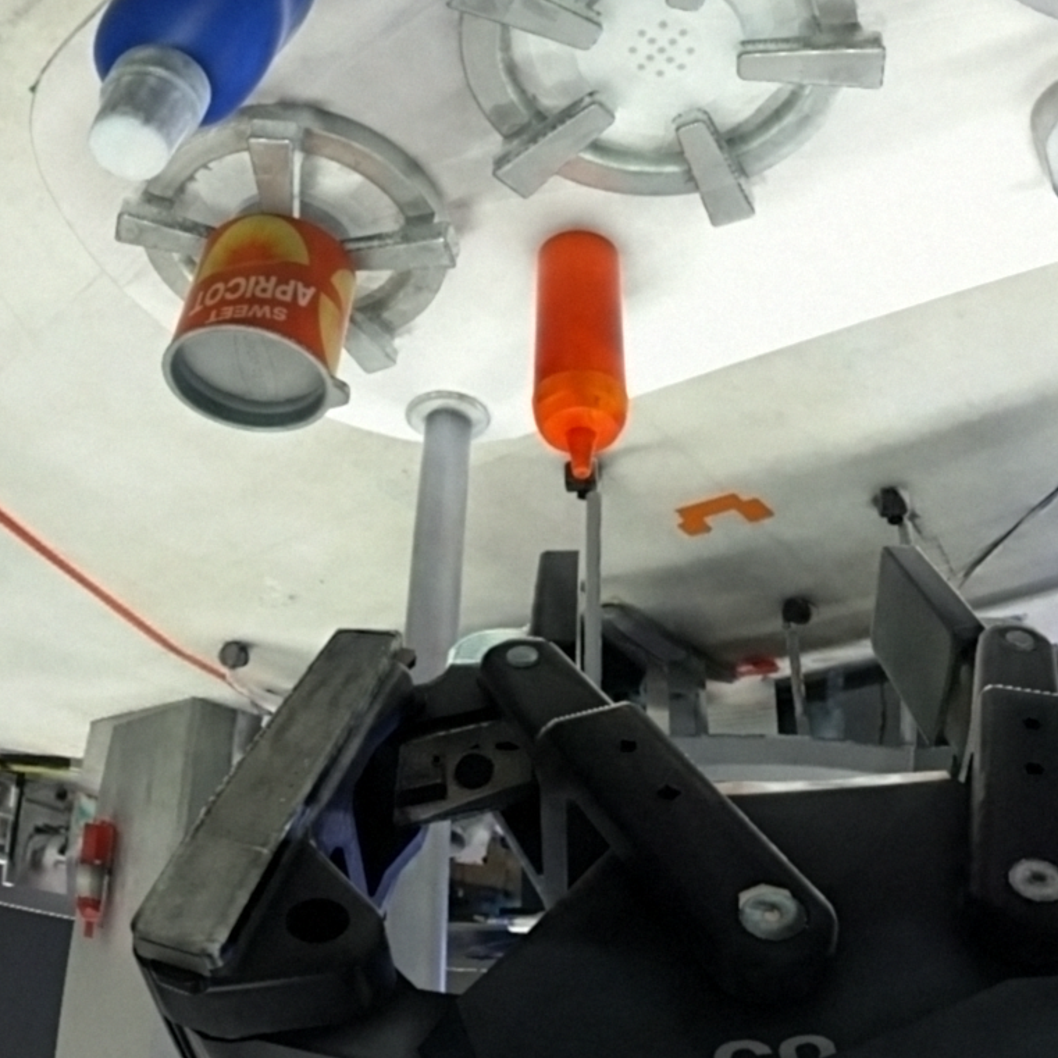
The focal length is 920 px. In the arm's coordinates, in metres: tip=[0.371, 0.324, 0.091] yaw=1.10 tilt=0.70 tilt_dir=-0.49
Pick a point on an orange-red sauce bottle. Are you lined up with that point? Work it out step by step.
Orange-red sauce bottle: pixel (566, 294)
Spot straight below the gripper: (675, 35)
Offset right in the picture ~ -0.036 m
Offset up in the picture ~ -0.098 m
Picture right, in the arm's axes = (cos(yaw), sin(yaw)) = (cos(1.10), sin(1.10)) = (0.454, 0.891)
Picture up, in the arm's axes = (-sin(yaw), cos(yaw)) = (-0.891, 0.454)
Move = offset right * picture right + offset up * picture up = -0.036 * (0.454, 0.891) + (-0.098) * (-0.891, 0.454) = (0.071, -0.077) m
Target = tip + move = (0.371, 0.324) + (0.071, -0.077) = (0.442, 0.247) m
Length of the move = sqrt(0.071**2 + (-0.077)**2) = 0.105 m
Lined up (within 0.02 m)? 0.105 >= 0.02, so no
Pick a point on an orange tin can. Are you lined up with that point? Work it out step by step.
Orange tin can: pixel (270, 269)
Spot straight below the gripper: (675, 35)
Offset right in the picture ~ -0.139 m
Offset up in the picture ~ -0.065 m
Picture right, in the arm's axes = (cos(yaw), sin(yaw)) = (cos(1.10), sin(1.10)) = (0.454, 0.891)
Picture up, in the arm's axes = (-sin(yaw), cos(yaw)) = (-0.891, 0.454)
Move = offset right * picture right + offset up * picture up = -0.139 * (0.454, 0.891) + (-0.065) * (-0.891, 0.454) = (-0.005, -0.153) m
Target = tip + move = (0.371, 0.324) + (-0.005, -0.153) = (0.366, 0.171) m
Length of the move = sqrt((-0.005)**2 + (-0.153)**2) = 0.153 m
Lined up (within 0.02 m)? 0.153 >= 0.02, so no
